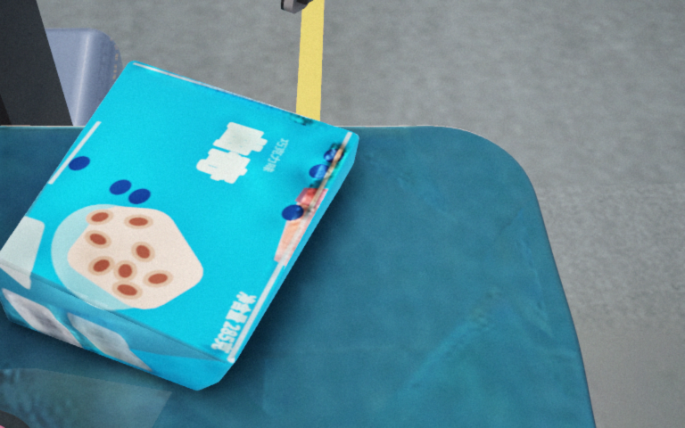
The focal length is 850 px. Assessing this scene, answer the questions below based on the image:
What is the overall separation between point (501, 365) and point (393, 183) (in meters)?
0.137

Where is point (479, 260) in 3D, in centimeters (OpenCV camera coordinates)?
(8.1, 2.8, 50.3)

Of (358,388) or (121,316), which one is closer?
(121,316)

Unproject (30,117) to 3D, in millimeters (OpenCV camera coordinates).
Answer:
(-292, -90, 793)

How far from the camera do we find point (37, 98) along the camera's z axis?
2.670 ft

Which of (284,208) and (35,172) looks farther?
(35,172)

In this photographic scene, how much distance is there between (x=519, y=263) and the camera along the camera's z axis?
50.4 centimetres

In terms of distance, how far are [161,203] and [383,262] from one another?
0.438ft

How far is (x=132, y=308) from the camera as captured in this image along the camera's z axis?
41.2 cm

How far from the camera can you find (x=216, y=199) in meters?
0.455

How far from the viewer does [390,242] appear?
1.666ft

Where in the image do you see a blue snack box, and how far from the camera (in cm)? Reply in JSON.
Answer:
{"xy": [160, 160], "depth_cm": 47.0}

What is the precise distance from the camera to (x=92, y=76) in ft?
3.939

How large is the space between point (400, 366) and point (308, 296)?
6.6 centimetres

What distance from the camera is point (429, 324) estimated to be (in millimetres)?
476

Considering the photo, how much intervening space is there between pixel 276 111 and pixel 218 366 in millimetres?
163

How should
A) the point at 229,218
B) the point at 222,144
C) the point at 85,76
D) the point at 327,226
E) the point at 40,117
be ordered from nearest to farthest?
the point at 229,218, the point at 222,144, the point at 327,226, the point at 40,117, the point at 85,76

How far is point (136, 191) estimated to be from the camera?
45.6cm
